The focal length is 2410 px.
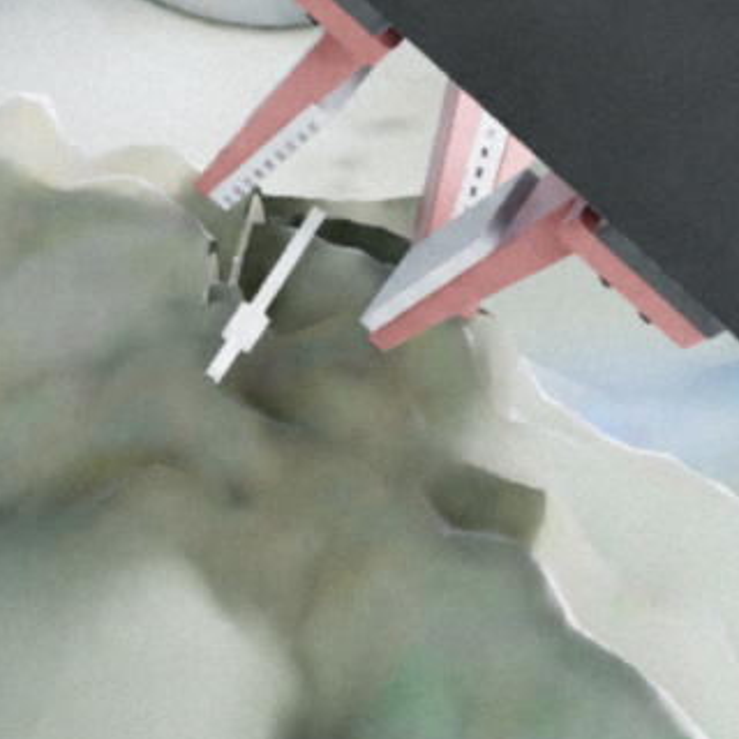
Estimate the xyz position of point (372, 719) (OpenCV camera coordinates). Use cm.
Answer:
(0.1, 6.0, 41.8)

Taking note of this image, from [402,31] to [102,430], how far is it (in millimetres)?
136

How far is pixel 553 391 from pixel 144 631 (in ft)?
0.57

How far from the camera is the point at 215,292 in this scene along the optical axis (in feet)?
1.48

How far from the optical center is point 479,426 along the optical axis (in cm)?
46.1

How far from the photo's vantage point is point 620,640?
1.511 feet

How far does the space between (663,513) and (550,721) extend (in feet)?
0.31

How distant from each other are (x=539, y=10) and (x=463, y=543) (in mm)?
139

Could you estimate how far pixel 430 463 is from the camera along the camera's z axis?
1.456ft

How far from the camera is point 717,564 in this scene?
490mm

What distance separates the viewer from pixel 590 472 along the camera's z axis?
1.567 ft

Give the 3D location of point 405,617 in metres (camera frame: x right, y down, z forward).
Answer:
(0.006, 0.042, 0.417)

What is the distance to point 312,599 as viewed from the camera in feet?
1.39

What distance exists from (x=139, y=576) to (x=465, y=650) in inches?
2.24

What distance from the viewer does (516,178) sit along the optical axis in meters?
0.38

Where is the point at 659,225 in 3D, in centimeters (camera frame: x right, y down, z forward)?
(4.0, -2.0, 32.7)

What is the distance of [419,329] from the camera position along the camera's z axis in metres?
0.40
